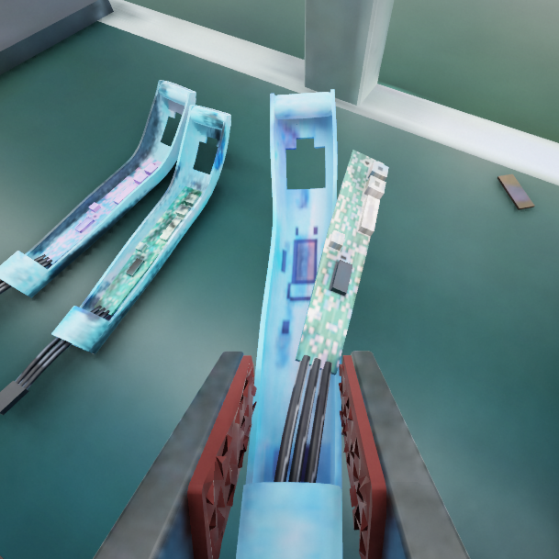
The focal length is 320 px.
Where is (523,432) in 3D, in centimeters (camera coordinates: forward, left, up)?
(14.0, -11.9, -7.5)

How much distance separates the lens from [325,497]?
0.196 ft

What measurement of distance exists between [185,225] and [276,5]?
0.32 meters

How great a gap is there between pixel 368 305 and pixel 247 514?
0.14 m

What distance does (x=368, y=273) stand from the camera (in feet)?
0.63

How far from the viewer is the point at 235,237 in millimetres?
213

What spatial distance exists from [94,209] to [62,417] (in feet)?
0.40

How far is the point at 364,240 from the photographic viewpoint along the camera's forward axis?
0.358ft

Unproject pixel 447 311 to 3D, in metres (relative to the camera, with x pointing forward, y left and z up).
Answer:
(0.175, -0.098, -0.020)

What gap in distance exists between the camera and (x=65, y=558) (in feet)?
0.45

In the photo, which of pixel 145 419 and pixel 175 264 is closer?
pixel 145 419

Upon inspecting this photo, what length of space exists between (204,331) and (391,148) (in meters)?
0.19

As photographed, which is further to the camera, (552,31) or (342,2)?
(552,31)

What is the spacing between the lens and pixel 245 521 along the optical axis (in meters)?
0.06

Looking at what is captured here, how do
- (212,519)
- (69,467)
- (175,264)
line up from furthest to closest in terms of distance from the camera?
(175,264) > (69,467) > (212,519)

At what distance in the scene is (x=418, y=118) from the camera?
25.9 centimetres

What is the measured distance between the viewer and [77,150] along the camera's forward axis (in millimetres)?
264
